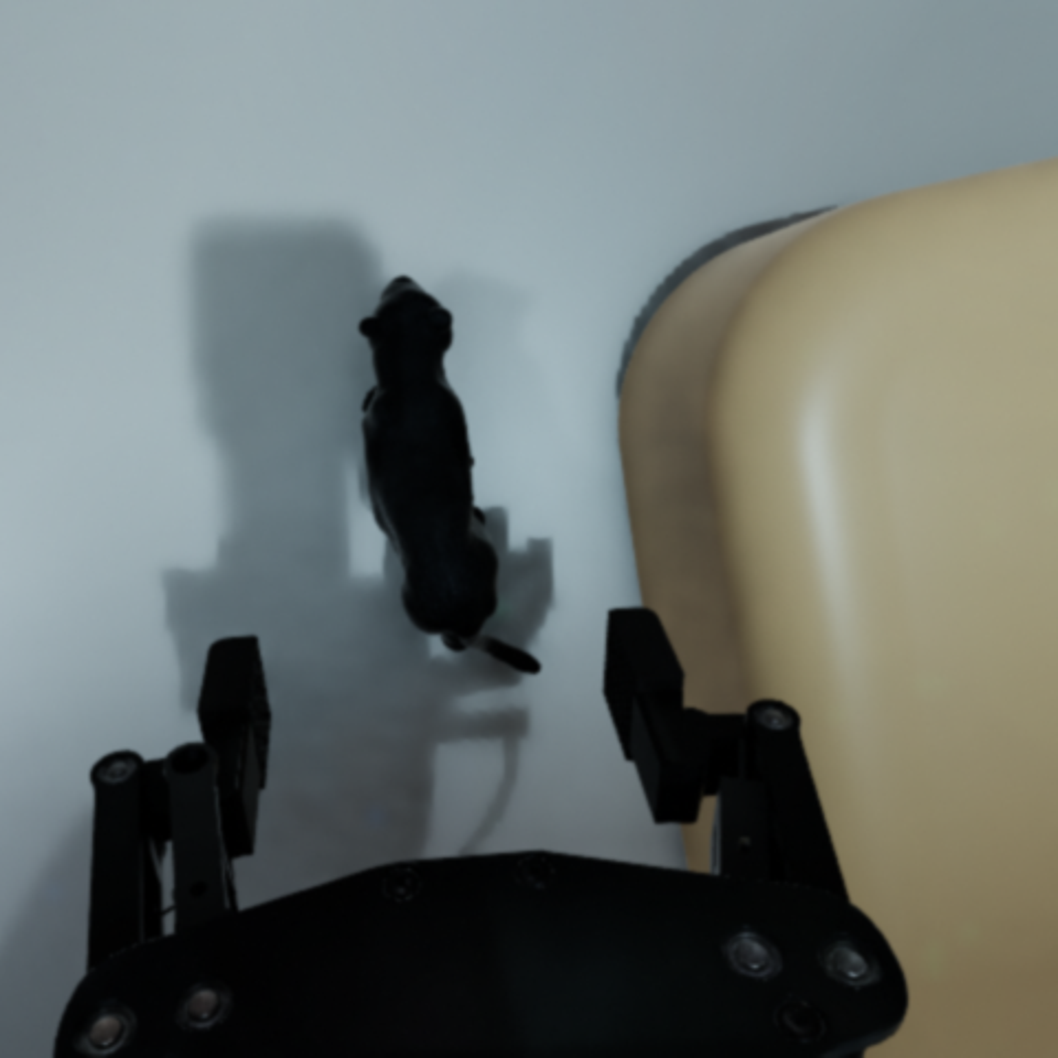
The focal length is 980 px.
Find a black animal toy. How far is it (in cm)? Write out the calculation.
Pixel: (452, 585)
Opposite edges: (381, 294), (472, 647)
Size in pixels = √((472 - 381)² + (647 - 294)²) = 365 px
Real size ≈ 8.8 cm
Distance = focal length × real size / size in pixels = 980 × 8.8 / 365 = 23.6 cm
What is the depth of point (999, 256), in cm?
19.6
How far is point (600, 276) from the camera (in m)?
0.27
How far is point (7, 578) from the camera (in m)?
0.27
